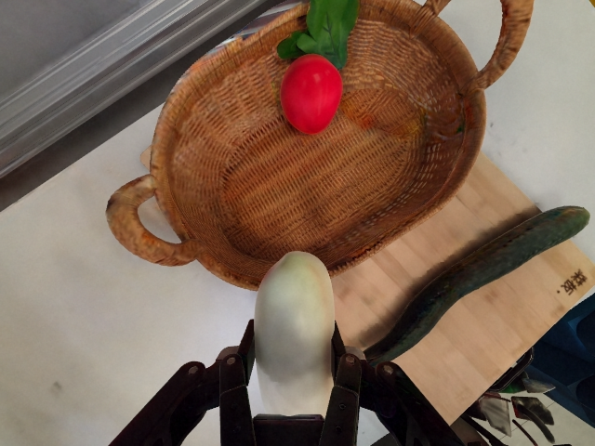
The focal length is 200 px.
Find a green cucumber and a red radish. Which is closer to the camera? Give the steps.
Green cucumber: at (472, 273), depth ≈ 24.2 cm
Red radish: at (309, 94), depth ≈ 21.1 cm
Depths: 21.1 < 24.2
Closer to the camera: red radish
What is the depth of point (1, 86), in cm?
32.4
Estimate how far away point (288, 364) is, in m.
0.116
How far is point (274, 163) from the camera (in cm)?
27.2
